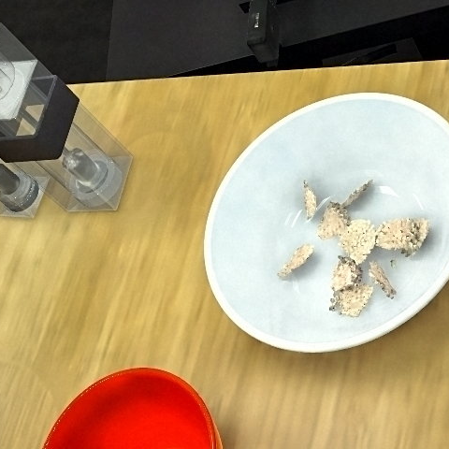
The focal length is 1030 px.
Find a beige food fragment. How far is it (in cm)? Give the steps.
Position in the image: (380, 276)
Opposite edges: (369, 262), (392, 299)
Size in the image = sqrt((392 - 369)^2 + (299 - 262)^2) = 44 px
True size: about 2.4 cm
Depth = focal length * true size / size in the image = 1030 * 2.4 / 44 = 56.2 cm
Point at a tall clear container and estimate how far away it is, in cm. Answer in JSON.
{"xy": [75, 153], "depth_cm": 65.6}
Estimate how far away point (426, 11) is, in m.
0.751
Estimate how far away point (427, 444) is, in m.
0.521
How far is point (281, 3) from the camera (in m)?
0.814
